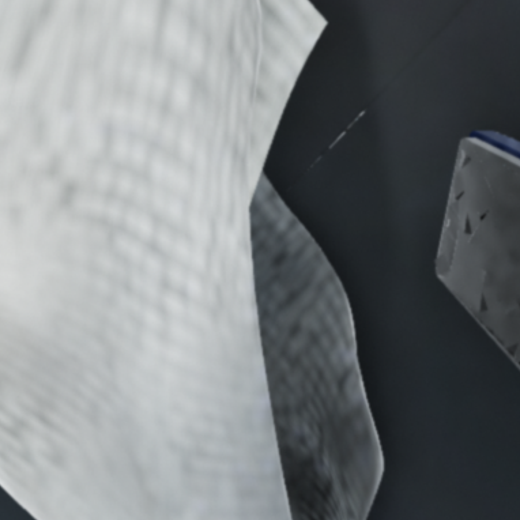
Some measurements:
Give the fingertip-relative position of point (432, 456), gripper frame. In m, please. Right 0.054 m, then down 0.063 m, then forward 0.006 m
